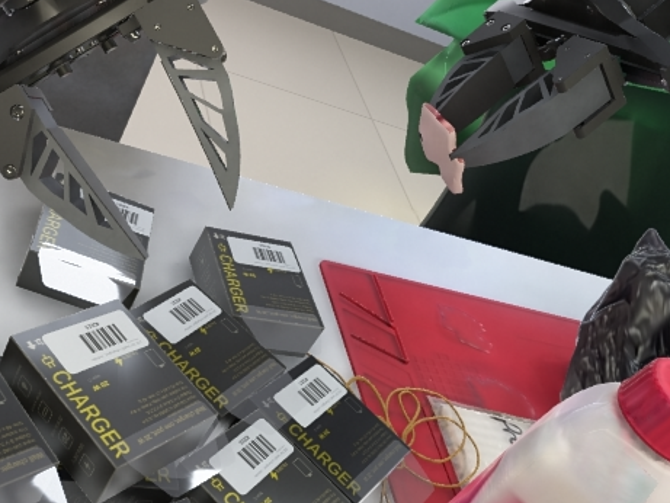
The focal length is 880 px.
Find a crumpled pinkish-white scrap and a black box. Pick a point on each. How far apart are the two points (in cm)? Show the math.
Crumpled pinkish-white scrap: at (432, 122), depth ≈ 48.5 cm
Black box: at (114, 397), depth ≈ 44.4 cm
Difference across the image ≈ 22.4 cm
Depth difference = 48.5 − 44.4 = 4.1 cm
Distance = √(difference across the image² + depth difference²) = √(22.4² + 4.1²) = 22.8 cm
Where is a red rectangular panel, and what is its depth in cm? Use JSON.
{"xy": [394, 343], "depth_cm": 69.3}
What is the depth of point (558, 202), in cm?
117.3
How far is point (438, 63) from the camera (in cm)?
120.1
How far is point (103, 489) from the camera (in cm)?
42.4
